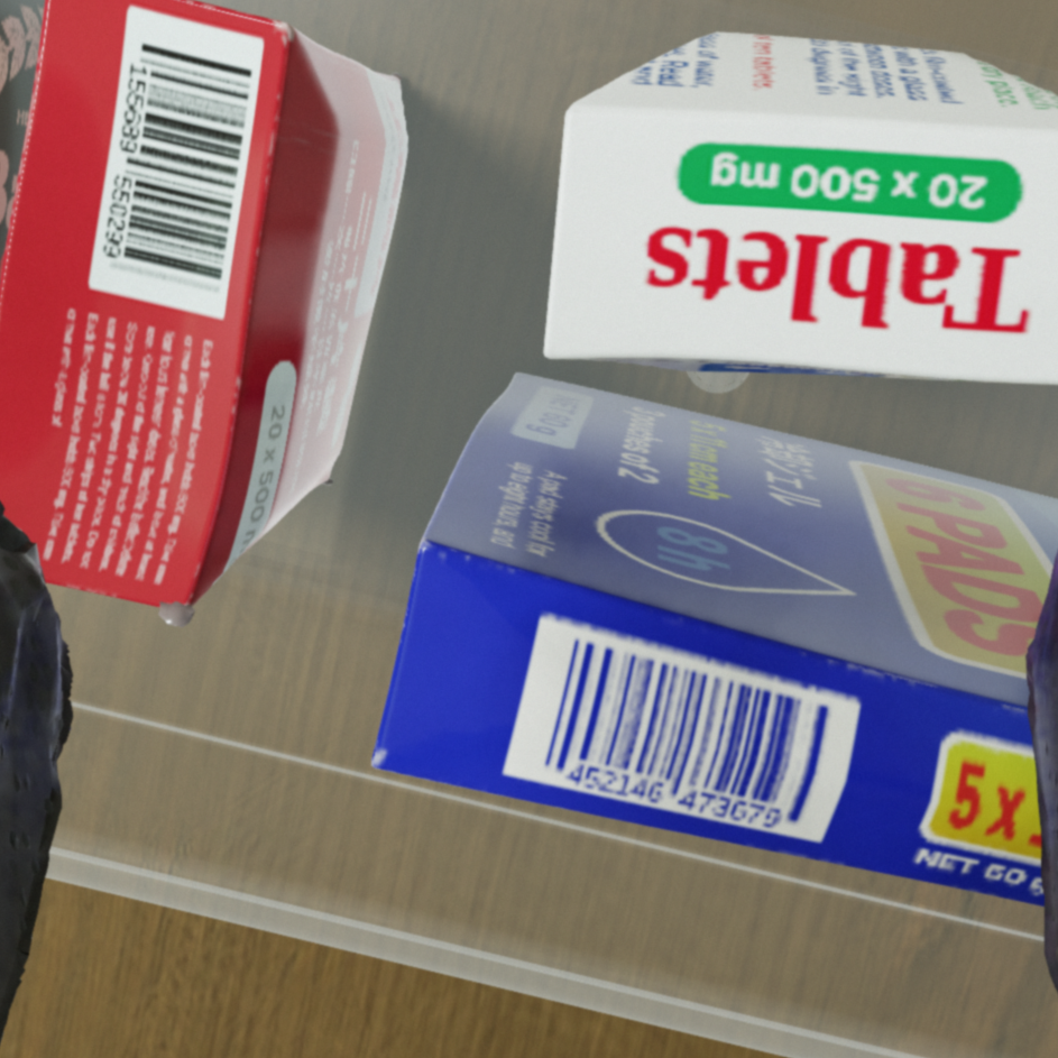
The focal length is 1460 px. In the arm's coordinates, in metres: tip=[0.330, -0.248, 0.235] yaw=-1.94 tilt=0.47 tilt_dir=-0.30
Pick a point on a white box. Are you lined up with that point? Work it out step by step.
White box: pixel (665, 208)
Going straight down, the gripper lands at: (610, 342)
Error right in the picture ≈ 0.008 m
Error up in the picture ≈ 0.023 m
Picture right, in the arm's axes = (cos(yaw), sin(yaw)) = (cos(-1.94), sin(-1.94)) = (-0.361, -0.933)
Picture up, in the arm's axes = (-sin(yaw), cos(yaw)) = (0.933, -0.361)
Move = error right × picture right + error up × picture up = 0.008 × (-0.361, -0.933) + 0.023 × (0.933, -0.361) = (0.019, -0.016) m
Target = tip + move = (0.330, -0.248) + (0.019, -0.016) = (0.349, -0.264) m
Distance to move = √(0.019² + (-0.016)²) = 0.025 m
Lined up (within 0.02 m)? 0.025 ≥ 0.02, so no
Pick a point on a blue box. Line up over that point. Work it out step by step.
Blue box: pixel (865, 736)
Going straight down, the gripper lands at: (610, 342)
Error right in the picture ≈ 0.029 m
Error up in the picture ≈ -0.032 m
Picture right, in the arm's axes = (cos(yaw), sin(yaw)) = (cos(-1.94), sin(-1.94)) = (-0.361, -0.933)
Picture up, in the arm's axes = (-sin(yaw), cos(yaw)) = (0.933, -0.361)
Move = error right × picture right + error up × picture up = 0.029 × (-0.361, -0.933) + (-0.032) × (0.933, -0.361) = (-0.040, -0.016) m
Target = tip + move = (0.330, -0.248) + (-0.040, -0.016) = (0.290, -0.264) m
Distance to move = √((-0.040)² + (-0.016)²) = 0.043 m
Lined up before the move (within 0.02 m)? 0.043 ≥ 0.02, so no
